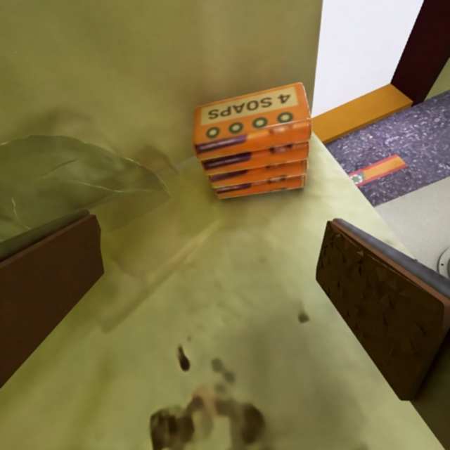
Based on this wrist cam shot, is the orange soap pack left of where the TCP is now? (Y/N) N
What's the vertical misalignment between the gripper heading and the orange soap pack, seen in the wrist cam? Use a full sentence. To bring the jaws onto the orange soap pack vertically in the wrist view, the gripper should travel 38 millimeters up.
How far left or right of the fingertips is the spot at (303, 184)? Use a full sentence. For the fingers to line up with the spot at (303, 184), the hand should shift 65 millimeters to the right.
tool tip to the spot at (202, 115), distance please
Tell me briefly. Distance from the fingertips to the spot at (202, 115): 97 millimeters.
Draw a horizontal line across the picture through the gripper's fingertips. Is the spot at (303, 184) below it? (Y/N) N.
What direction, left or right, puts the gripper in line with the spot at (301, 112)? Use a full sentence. For alignment with the spot at (301, 112), the direction of travel is right.
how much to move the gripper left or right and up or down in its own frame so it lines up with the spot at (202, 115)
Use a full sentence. Move the gripper 8 millimeters to the left and 54 millimeters up.
